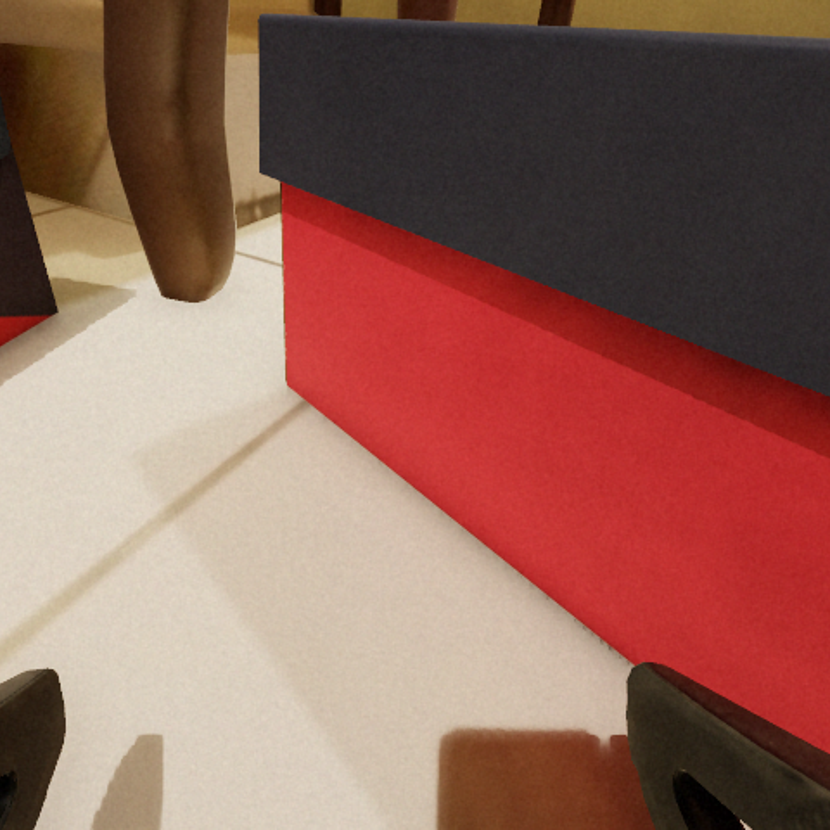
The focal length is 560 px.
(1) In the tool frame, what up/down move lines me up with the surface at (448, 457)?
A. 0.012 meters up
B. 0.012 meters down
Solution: A
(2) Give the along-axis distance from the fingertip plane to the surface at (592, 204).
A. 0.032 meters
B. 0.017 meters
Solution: A
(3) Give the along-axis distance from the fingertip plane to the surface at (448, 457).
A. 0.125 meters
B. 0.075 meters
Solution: B
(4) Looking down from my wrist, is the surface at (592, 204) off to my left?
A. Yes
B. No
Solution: B
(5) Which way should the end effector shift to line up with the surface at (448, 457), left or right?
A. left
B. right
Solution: B
